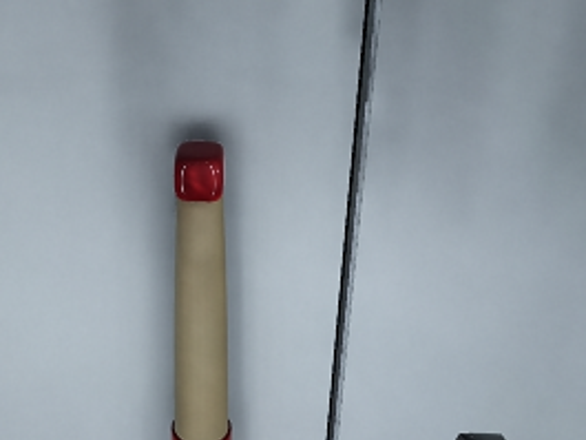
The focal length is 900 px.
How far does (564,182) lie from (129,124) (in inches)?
4.05

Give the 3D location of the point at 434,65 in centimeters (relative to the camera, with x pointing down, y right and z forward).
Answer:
(-3.4, 3.1, 20.1)

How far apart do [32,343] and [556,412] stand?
0.14 metres

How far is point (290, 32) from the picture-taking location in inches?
7.67

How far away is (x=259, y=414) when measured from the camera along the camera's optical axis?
257mm

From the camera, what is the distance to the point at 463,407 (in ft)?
0.85

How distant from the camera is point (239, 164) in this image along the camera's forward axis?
0.21m

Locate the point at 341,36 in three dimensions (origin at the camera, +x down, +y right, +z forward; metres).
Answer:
(-0.040, 0.010, 0.196)

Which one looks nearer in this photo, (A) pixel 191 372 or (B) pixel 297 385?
(A) pixel 191 372

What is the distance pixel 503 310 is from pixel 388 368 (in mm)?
34

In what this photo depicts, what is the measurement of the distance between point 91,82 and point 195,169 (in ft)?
0.10

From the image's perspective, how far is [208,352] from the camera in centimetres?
22.5

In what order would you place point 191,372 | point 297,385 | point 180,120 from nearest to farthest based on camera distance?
point 180,120 → point 191,372 → point 297,385

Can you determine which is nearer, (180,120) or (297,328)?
(180,120)

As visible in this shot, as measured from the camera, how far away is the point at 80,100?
7.91 inches

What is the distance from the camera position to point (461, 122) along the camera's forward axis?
0.21 m

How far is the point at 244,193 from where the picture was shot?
0.712 ft
